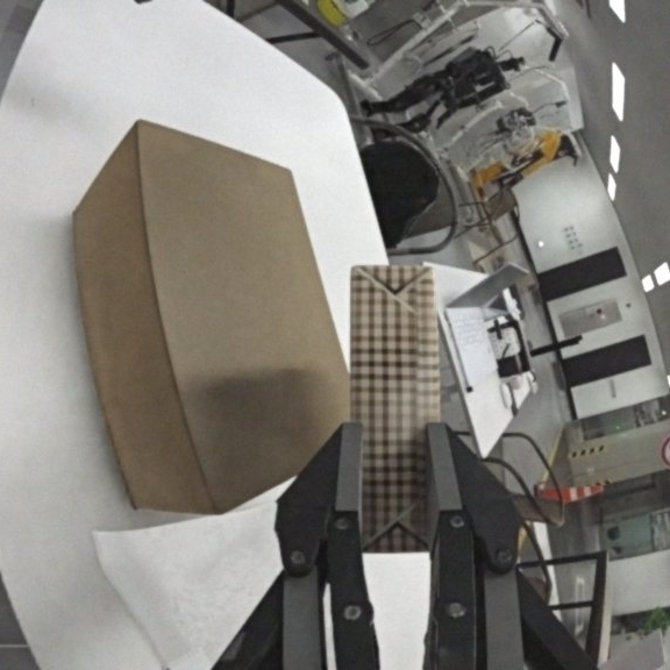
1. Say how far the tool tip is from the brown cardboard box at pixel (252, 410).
About 10.1 cm.
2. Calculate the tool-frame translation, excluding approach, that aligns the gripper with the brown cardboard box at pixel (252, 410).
7.1 cm to the left and 3.3 cm down.
